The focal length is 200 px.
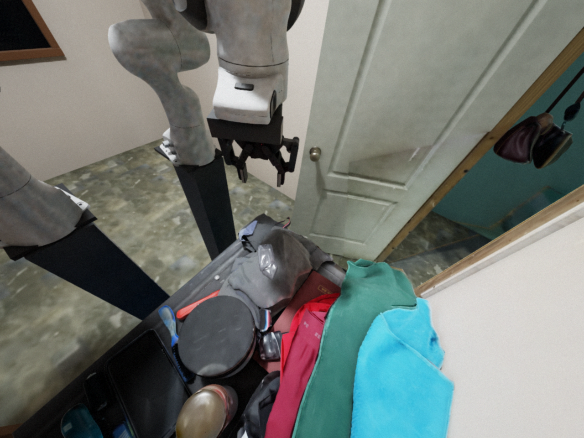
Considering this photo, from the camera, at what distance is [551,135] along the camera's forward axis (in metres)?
0.872

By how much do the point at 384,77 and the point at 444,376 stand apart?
37.92 inches

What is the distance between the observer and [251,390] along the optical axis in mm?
372

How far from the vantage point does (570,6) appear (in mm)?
611

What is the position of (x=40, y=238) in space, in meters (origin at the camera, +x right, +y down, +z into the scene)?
(-0.608, 0.047, 0.481)

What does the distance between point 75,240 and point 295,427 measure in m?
0.686

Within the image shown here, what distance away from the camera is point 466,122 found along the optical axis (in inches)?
34.93

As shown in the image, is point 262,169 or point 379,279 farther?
point 262,169

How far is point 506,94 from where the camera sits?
794 millimetres

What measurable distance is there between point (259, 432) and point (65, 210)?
0.668 metres

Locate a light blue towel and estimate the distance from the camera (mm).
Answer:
(400,344), 312 mm

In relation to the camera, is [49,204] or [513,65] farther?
[513,65]

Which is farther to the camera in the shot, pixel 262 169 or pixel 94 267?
pixel 262 169

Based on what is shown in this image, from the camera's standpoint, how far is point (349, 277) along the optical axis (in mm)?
492

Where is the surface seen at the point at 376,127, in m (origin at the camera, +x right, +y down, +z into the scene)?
(0.405, -0.440, 0.949)

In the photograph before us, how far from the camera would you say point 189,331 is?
0.317 m

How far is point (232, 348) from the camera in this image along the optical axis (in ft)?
1.014

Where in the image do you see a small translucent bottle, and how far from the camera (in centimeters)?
(266, 255), 45.0 centimeters

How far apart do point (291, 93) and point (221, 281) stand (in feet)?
5.030
